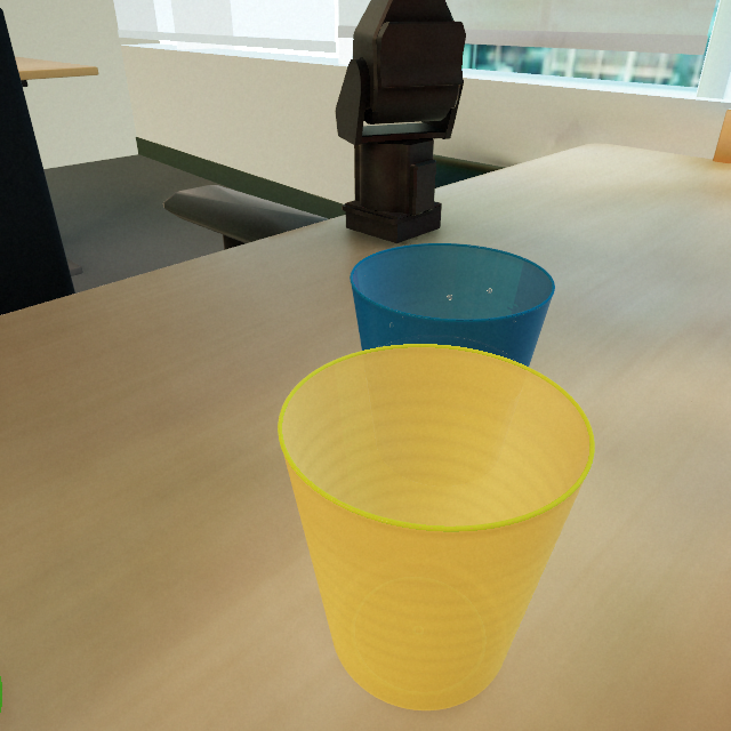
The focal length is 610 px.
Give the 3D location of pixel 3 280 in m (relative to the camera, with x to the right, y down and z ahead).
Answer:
(-0.490, -0.115, 0.828)

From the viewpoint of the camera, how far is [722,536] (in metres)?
0.229

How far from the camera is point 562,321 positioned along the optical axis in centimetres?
38.7

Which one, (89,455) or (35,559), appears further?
(89,455)

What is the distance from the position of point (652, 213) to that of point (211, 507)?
532 mm

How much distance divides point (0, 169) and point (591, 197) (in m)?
0.721

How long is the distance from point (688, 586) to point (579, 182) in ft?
1.925

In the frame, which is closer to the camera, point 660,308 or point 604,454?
point 604,454

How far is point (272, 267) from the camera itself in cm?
46.7

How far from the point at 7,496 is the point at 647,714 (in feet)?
0.788

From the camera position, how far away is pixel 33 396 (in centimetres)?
31.0

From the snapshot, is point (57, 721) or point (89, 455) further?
point (89, 455)

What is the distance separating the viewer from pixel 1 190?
2.586 feet

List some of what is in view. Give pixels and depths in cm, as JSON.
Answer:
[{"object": "yellow plastic cup", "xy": [423, 593], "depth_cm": 13.3}]

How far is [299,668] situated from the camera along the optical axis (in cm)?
18.2

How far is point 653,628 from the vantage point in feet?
0.638

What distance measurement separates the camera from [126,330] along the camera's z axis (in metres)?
0.375

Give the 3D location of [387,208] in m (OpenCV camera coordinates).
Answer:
(0.019, -0.131, 0.510)
